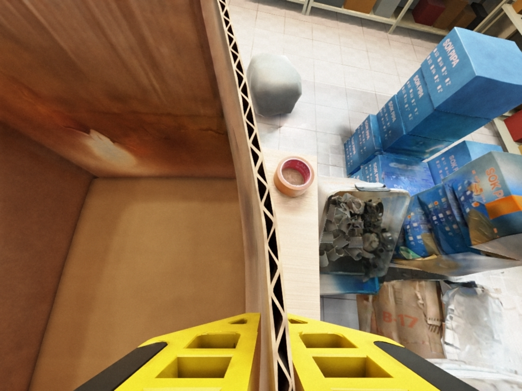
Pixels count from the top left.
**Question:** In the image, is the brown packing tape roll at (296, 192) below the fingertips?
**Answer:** No.

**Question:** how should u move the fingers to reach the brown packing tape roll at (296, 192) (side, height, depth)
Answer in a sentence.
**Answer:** In the end effector's own frame, reaching the brown packing tape roll at (296, 192) takes a move of 8.6cm right, 3.0cm up and 41.9cm forward.

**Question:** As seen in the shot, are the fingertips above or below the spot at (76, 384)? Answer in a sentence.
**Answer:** In the shot, the fingertips are above the spot at (76, 384).

